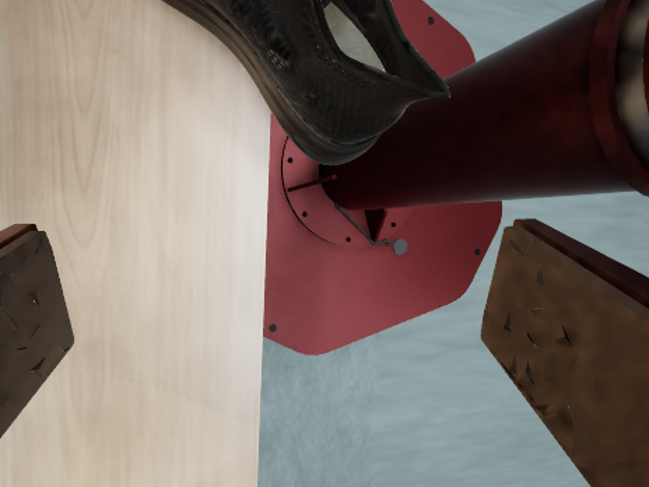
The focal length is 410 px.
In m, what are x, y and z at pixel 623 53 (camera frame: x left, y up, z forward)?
(-0.155, 0.098, 0.238)

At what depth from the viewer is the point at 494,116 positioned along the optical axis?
32.5 centimetres

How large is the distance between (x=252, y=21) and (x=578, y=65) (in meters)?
0.192

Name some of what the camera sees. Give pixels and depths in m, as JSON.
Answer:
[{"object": "dark sneaker", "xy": [315, 80], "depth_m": 0.241}]

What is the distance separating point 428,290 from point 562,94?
526 millimetres

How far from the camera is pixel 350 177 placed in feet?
1.865

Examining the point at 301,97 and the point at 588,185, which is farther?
the point at 588,185

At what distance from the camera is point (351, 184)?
0.575 m

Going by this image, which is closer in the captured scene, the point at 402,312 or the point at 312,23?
the point at 312,23

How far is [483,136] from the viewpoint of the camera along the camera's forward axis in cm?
33.9

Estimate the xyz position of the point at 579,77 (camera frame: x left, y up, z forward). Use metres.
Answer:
(-0.147, 0.096, 0.263)

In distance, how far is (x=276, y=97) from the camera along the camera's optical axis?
0.925 feet

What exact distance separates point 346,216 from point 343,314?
0.547 ft

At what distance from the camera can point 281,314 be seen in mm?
665

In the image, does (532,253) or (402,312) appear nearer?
(532,253)

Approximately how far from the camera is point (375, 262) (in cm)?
72.4

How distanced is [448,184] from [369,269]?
1.087 ft

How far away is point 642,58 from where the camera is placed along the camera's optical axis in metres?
0.229
